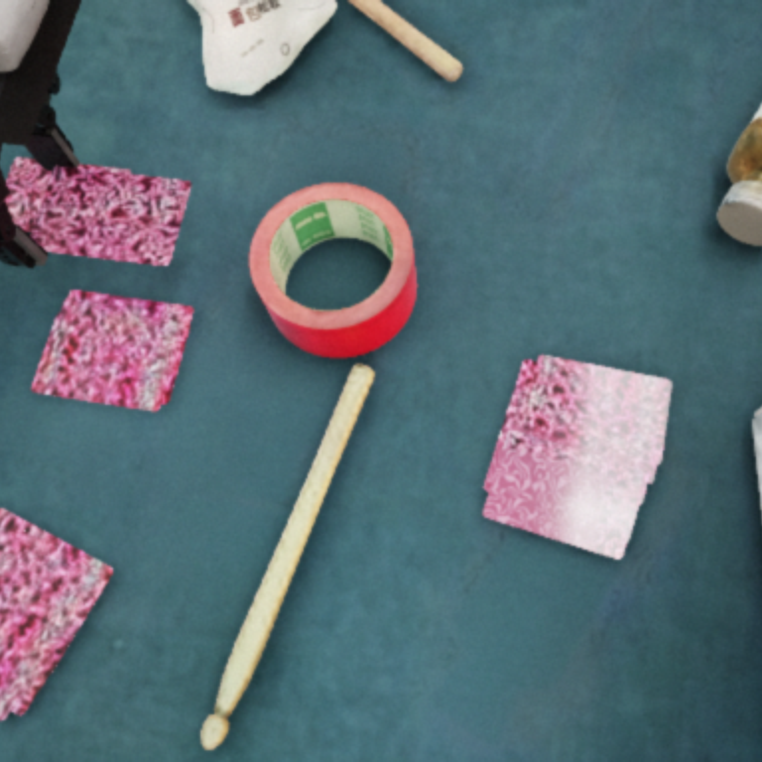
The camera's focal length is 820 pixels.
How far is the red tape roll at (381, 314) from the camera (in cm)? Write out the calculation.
Real size ≈ 10.9 cm
Edges: (333, 182), (333, 356)
Size in pixels = 356 − 182 = 174 px
Distance = focal length × real size / size in pixels = 820 × 10.9 / 174 = 51.4 cm
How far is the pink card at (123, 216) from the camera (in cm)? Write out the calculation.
Real size ≈ 8.5 cm
Edges: (39, 206), (180, 224)
Size in pixels = √((180 − 39)² + (224 − 206)²) = 142 px
Distance = focal length × real size / size in pixels = 820 × 8.5 / 142 = 49.1 cm
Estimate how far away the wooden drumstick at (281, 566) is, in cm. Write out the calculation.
Real size ≈ 23.3 cm
Edges: (207, 749), (363, 365)
Size in pixels = √((363 − 207)² + (749 − 365)²) = 414 px
Distance = focal length × real size / size in pixels = 820 × 23.3 / 414 = 46.1 cm
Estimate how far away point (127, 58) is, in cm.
61.2
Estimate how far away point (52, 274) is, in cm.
55.5
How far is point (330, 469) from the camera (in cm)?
49.3
